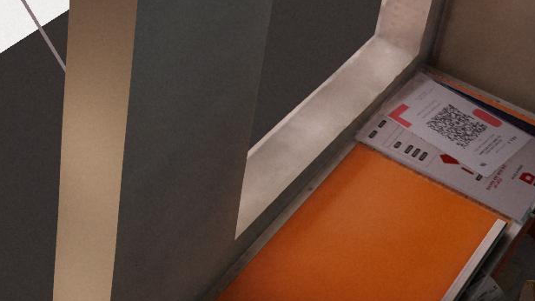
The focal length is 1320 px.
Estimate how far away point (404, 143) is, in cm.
212.3
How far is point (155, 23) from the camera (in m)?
1.358
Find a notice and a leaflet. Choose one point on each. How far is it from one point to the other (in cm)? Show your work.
Notice: pixel (479, 143), depth ~ 215.4 cm
Leaflet: pixel (514, 199), depth ~ 205.6 cm
Difference in the image plane ~ 9.1 cm
Depth difference = 215.4 - 205.6 = 9.8 cm
Total distance = sqrt(difference in the image plane**2 + depth difference**2) = sqrt(9.1**2 + 9.8**2) = 13.4 cm
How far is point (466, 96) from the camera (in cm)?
225.8
